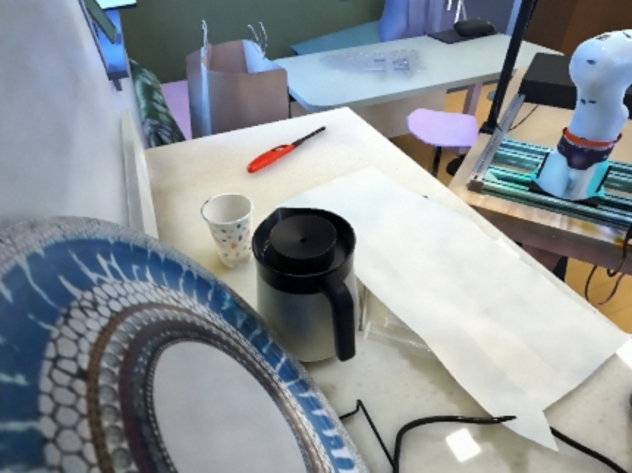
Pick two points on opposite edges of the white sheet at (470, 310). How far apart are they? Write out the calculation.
Physical size ≈ 59.0 cm
Endpoints: (302, 191), (577, 386)
Apparent size = √((577 − 302)² + (386 − 191)²) = 337 px
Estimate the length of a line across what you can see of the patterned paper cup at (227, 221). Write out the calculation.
Physical size ≈ 13.1 cm
Endpoints: (227, 193), (227, 266)
Apparent size = 266 − 193 = 73 px
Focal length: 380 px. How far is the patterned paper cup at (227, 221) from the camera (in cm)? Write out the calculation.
Distance from the camera = focal length × physical size ÷ apparent size = 380 × 13.1 ÷ 73 = 68.2 cm
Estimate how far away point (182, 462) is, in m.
0.225
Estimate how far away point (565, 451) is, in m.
0.450
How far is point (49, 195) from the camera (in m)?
0.330
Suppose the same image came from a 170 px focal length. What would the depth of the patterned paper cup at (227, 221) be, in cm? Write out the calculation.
Distance from the camera = focal length × physical size ÷ apparent size = 170 × 13.1 ÷ 73 = 30.5 cm
